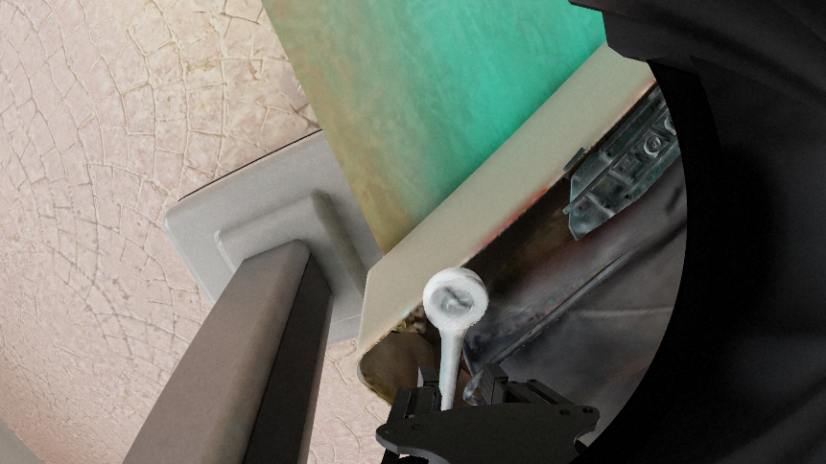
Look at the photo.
Input: how much further does the gripper need to advance to be level with pixel (475, 269)
Measure in m. No need to be exact.
Output: Close to 0.06 m.
Input: how much further does the gripper need to advance to be level with pixel (315, 388)
Measure in m. No need to be exact.
Output: Close to 0.35 m.
Input: How far must the arm move sideways so the gripper is aligned with pixel (558, 205), in m? No need to be exact.
Output: From here, 0.06 m to the right.
Input: Does reaching pixel (315, 388) mean moving the hand left or right?
Output: Going by the photo, left.
Input: Need to know: does aligning with pixel (475, 269) require a leftward move of the jaws? Write 1 for yes and 0 for no.
Output: 0
